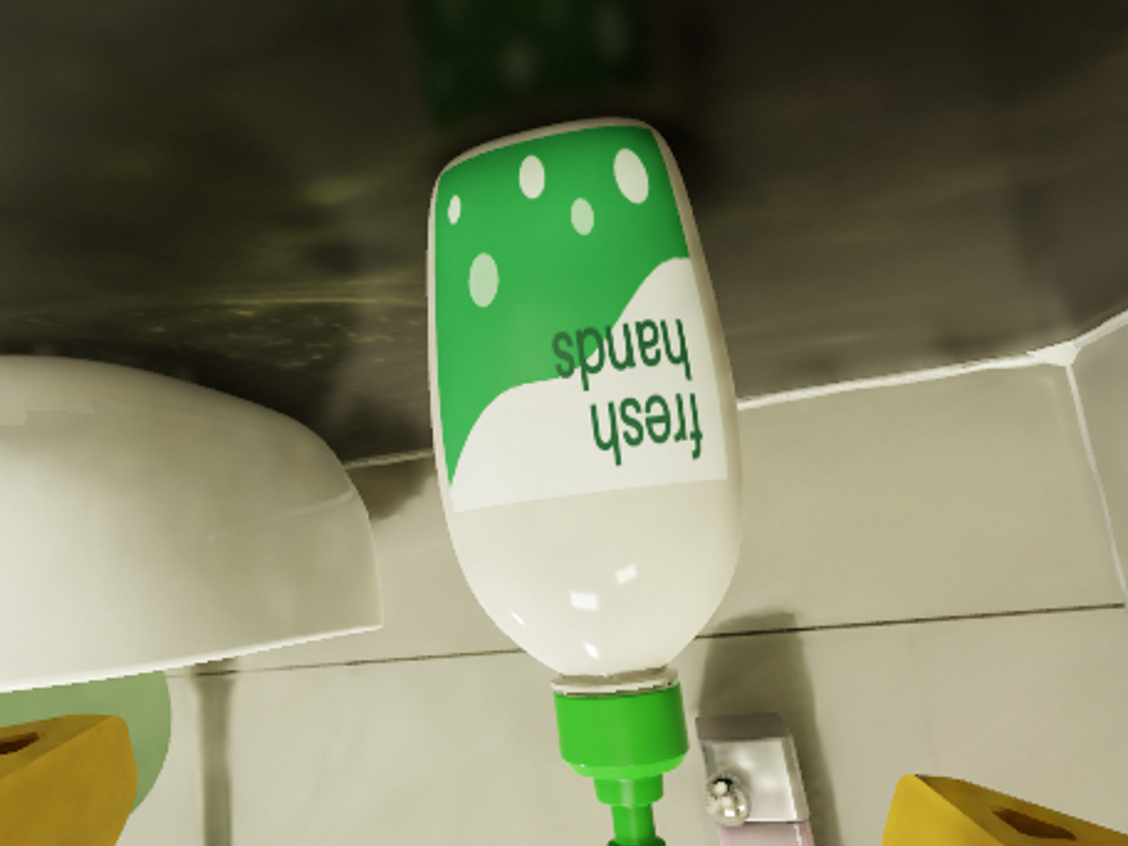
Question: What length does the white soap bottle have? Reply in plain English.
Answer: Somewhere around 129 mm.

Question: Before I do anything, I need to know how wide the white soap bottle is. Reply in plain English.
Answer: Looks like 68 mm.

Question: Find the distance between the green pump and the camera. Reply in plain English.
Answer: It's about 152 mm away.

